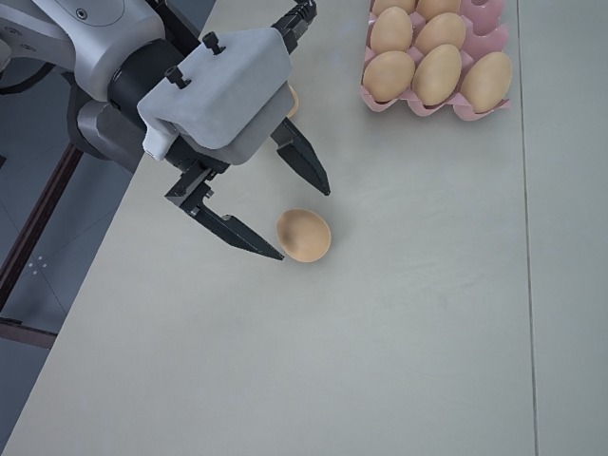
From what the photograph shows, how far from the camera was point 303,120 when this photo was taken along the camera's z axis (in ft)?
0.947

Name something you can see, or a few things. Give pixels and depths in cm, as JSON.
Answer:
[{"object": "egg", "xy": [393, 36], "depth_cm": 24.8}]

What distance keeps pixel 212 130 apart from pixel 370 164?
0.696 ft

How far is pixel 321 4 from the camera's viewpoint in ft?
1.132

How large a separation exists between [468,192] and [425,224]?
59 mm

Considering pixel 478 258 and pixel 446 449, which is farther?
pixel 478 258

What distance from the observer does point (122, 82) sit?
0.420 feet

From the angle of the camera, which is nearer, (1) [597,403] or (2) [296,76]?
(1) [597,403]

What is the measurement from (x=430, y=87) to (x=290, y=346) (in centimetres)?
26.9

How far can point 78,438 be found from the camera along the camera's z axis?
20.3 cm

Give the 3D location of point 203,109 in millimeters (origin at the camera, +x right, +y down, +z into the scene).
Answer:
(-31, -37, 80)

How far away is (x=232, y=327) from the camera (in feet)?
0.737

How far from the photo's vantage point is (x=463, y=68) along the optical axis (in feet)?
0.827

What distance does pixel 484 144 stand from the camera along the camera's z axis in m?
0.273

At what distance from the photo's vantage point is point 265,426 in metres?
0.202

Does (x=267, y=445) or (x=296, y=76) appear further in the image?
(x=296, y=76)

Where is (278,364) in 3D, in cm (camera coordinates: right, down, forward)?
(-2.1, 11.4, 21.5)

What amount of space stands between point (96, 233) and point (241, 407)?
118.9cm
